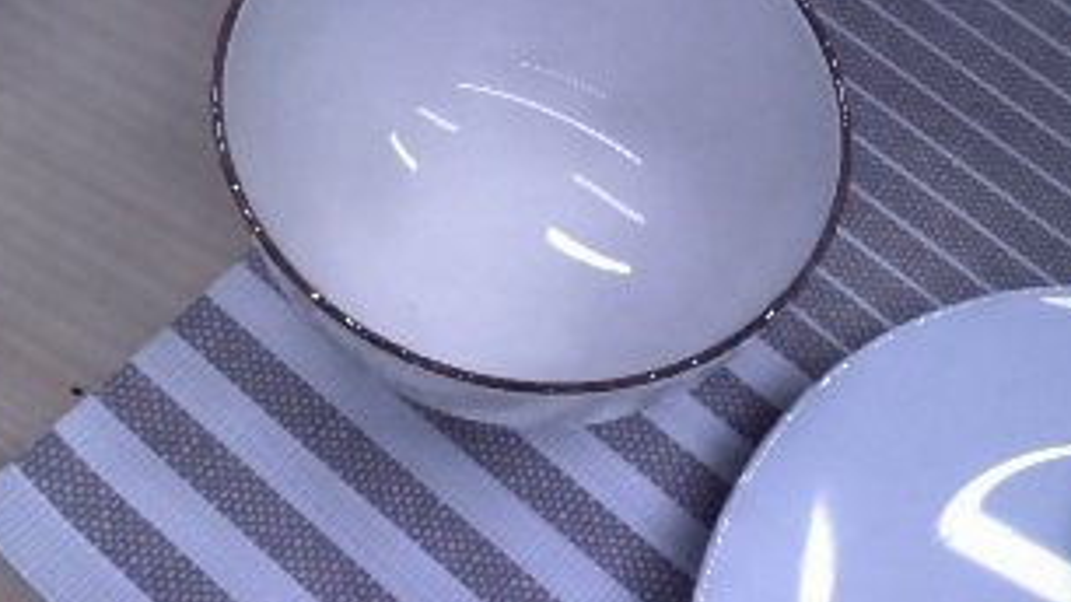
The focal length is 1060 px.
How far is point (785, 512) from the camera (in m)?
0.223
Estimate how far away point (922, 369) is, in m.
0.235
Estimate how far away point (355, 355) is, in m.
0.187
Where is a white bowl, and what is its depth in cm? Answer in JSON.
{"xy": [684, 169], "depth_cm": 24.3}
